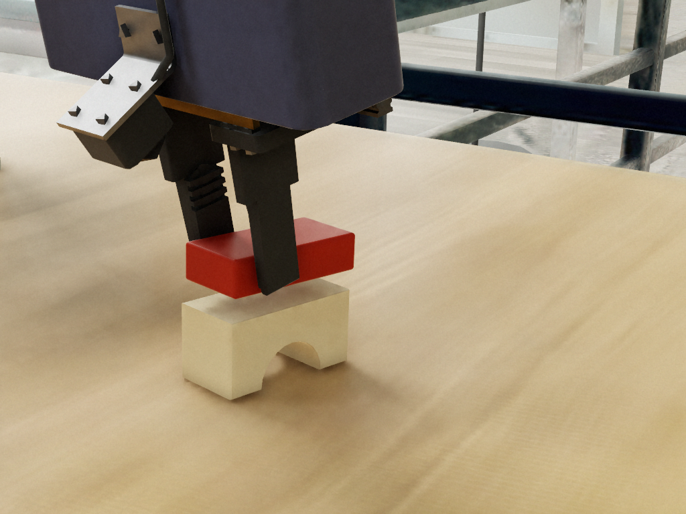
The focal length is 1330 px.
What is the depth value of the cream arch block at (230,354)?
48.3 centimeters
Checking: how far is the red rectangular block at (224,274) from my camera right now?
47.9 centimeters
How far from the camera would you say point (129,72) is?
44.3 centimeters
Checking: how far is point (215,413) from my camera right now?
47.8 centimeters
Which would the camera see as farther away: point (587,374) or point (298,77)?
Point (587,374)
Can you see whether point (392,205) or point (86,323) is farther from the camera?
Point (392,205)
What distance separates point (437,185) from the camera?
79.7 centimeters
